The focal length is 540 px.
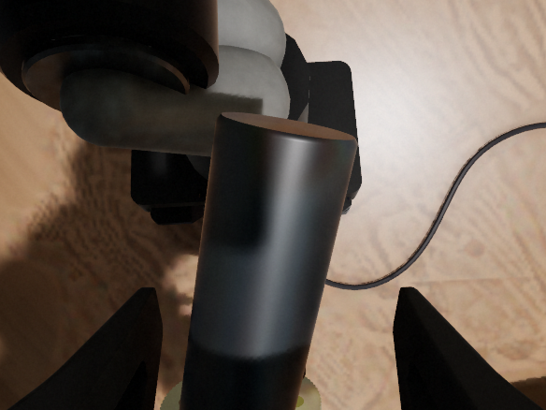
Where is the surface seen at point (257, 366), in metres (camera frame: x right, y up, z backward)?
(-0.003, -0.027, -0.090)

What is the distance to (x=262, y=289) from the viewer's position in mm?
86

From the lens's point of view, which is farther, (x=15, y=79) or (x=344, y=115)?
(x=344, y=115)

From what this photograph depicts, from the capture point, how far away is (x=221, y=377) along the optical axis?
92 mm

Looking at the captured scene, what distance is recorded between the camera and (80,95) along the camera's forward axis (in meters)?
0.129

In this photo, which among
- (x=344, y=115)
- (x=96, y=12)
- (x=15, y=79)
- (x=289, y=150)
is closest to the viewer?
(x=289, y=150)

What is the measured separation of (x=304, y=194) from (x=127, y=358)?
0.043m

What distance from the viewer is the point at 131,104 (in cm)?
13.3

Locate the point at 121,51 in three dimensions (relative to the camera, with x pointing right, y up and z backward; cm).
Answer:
(-3.5, 3.5, -12.4)

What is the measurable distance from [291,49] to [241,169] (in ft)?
0.431

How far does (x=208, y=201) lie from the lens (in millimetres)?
91

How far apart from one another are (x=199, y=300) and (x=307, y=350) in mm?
22

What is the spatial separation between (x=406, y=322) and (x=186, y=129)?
8.0cm

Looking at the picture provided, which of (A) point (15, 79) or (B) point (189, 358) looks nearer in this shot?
(B) point (189, 358)

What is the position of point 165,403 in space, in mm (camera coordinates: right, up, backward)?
(-57, -106, -286)

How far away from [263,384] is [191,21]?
0.085 meters

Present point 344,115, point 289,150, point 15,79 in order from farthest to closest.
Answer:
point 344,115 > point 15,79 > point 289,150

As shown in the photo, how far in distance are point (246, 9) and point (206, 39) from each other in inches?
1.86

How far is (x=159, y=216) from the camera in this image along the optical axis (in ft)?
0.863

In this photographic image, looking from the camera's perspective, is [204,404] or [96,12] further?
[96,12]

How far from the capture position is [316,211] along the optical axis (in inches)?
3.34

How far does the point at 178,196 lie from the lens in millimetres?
235

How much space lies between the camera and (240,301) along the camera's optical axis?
0.287ft
